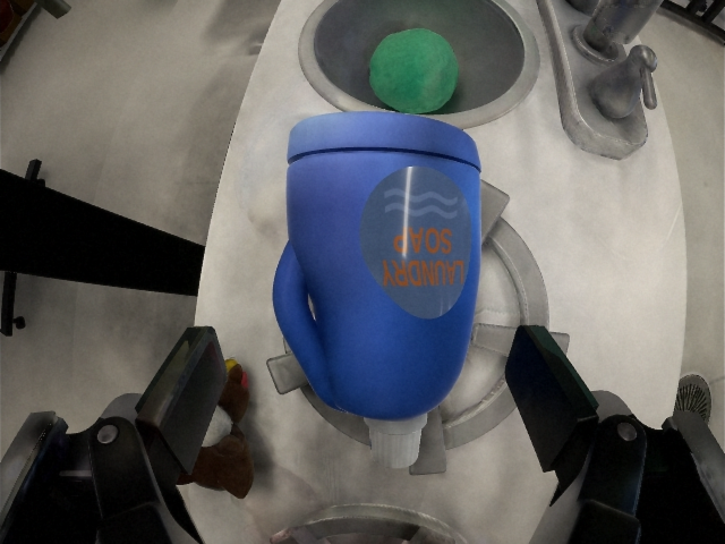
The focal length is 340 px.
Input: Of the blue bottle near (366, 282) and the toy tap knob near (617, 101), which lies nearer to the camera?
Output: the blue bottle
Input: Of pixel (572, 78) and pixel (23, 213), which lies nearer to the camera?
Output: pixel (572, 78)
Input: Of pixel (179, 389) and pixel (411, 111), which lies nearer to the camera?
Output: pixel (179, 389)
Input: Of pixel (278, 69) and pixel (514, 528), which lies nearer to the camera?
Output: pixel (514, 528)
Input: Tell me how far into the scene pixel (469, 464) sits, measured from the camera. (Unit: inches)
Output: 6.0 inches
